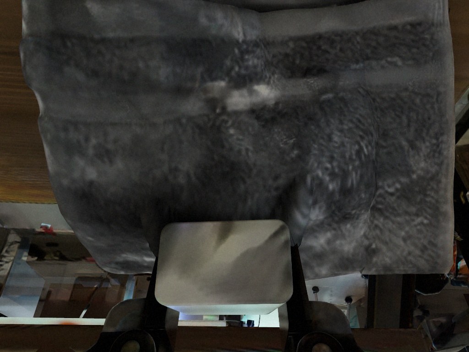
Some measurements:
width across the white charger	37 millimeters.
